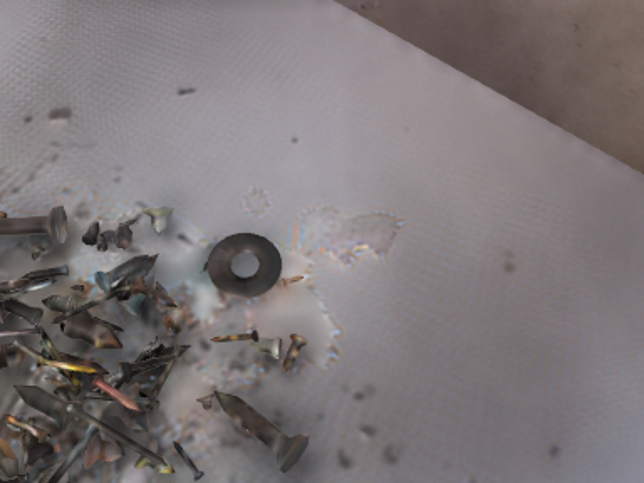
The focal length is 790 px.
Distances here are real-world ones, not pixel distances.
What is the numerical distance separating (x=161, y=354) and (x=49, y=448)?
0.113 ft

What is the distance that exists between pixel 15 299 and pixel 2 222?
0.076ft

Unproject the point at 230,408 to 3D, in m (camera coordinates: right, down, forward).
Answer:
(-0.022, 0.041, 0.194)

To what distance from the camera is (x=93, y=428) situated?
0.18 metres

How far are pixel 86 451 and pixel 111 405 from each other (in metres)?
0.01

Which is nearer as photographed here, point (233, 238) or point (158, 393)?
point (158, 393)

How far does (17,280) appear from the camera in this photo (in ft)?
0.65

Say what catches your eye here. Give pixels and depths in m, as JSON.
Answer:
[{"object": "dark metal washer", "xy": [222, 277], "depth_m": 0.216}]

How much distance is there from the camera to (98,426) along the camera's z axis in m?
0.19

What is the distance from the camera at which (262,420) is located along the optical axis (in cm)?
19.2

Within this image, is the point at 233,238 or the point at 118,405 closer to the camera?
the point at 118,405

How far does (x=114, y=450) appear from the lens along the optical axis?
0.616ft

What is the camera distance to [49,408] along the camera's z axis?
0.627 feet

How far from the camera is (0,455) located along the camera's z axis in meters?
0.18

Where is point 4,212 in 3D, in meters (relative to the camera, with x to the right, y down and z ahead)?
(-0.090, -0.008, 0.222)

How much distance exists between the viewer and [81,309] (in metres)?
0.20

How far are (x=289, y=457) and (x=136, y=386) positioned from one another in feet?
0.14
